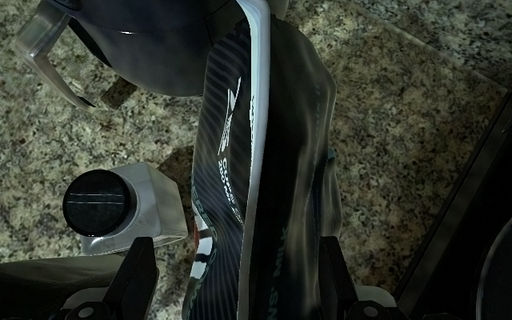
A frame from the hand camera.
how far till the fingertips are even with point (x=474, y=39)
Use a full sentence. Along where the gripper points, the separation between its tips and point (x=474, y=39) is 339 mm.
Along the gripper's forward direction, how far do the fingertips have left to point (x=24, y=191)? Use a full sentence. The approach depth from the fingertips to point (x=24, y=191) is about 283 mm.
Where do I need to move, side to side and up and down, to be pointing at point (x=474, y=39)? Use a full sentence. The planar move that aligns the end effector with point (x=474, y=39) is 278 mm to the right and 68 mm up.
How much approach distance remains between the fingertips and point (x=409, y=233)? Use a full sentence. The approach depth from the fingertips to point (x=409, y=233) is about 248 mm.
